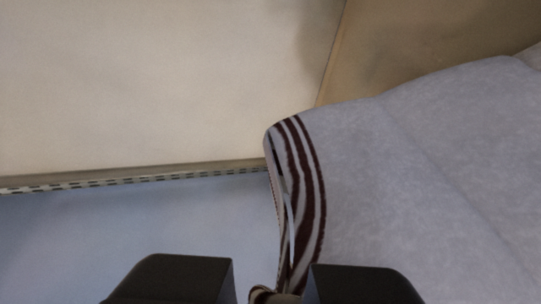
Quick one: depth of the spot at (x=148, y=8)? 30.8 cm, roughly.
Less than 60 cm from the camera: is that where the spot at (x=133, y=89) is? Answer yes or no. yes
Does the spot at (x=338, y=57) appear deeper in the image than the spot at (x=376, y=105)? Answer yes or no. yes
